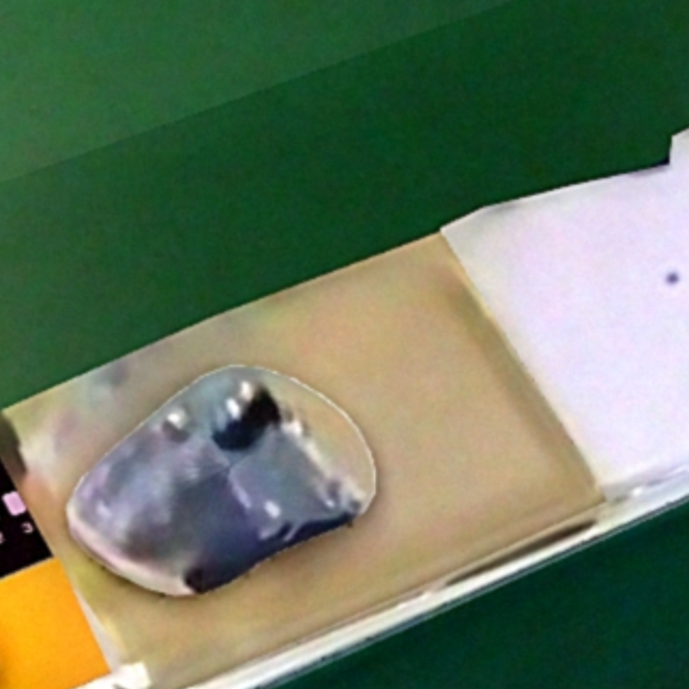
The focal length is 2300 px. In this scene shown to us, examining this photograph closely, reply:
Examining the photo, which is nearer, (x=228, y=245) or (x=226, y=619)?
(x=226, y=619)

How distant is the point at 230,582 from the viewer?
206.1 centimetres

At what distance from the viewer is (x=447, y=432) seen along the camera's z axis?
2.145 metres

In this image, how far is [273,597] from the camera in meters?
2.055

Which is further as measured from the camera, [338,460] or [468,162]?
[468,162]

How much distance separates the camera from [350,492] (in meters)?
2.076

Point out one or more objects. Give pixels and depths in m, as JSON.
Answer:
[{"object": "cardboard sheet", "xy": [468, 400], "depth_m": 2.165}]

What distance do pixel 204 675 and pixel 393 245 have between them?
50.95 inches

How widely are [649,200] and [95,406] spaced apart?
0.588 metres

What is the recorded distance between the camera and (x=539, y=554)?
2055 millimetres

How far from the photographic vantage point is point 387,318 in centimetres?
222.3

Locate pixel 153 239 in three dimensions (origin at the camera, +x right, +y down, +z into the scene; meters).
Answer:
(-0.269, -0.148, 3.248)

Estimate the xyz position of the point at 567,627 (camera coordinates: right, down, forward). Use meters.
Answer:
(0.197, 0.250, 2.028)

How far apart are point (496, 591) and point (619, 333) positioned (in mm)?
303

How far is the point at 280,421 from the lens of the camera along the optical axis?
6.930ft

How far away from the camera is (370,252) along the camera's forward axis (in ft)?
10.556

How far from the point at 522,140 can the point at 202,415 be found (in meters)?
1.313
